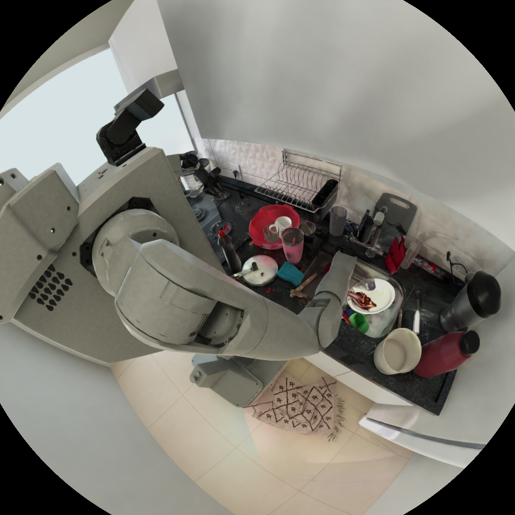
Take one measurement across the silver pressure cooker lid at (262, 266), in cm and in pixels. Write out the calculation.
Actual size ≈ 17.3 cm
Edges: (246, 283), (272, 257)
Size in the image = √((272 − 246)² + (283 − 257)²) = 37 px
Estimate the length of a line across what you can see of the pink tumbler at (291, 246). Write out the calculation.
Actual size ≈ 8.3 cm
Edges: (283, 246), (303, 246)
Size in the image = 303 − 283 = 20 px
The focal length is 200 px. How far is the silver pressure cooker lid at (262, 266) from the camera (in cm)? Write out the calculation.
Distance from the camera = focal length × actual size / size in the image = 200 × 17.3 / 37 = 93.5 cm
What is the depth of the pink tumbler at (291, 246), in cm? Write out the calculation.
Distance from the camera = focal length × actual size / size in the image = 200 × 8.3 / 20 = 83.0 cm
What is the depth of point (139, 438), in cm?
97.9
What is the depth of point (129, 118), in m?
0.231
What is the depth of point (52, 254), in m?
0.166
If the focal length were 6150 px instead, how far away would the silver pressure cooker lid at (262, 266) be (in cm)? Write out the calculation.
Distance from the camera = focal length × actual size / size in the image = 6150 × 17.3 / 37 = 2875.5 cm
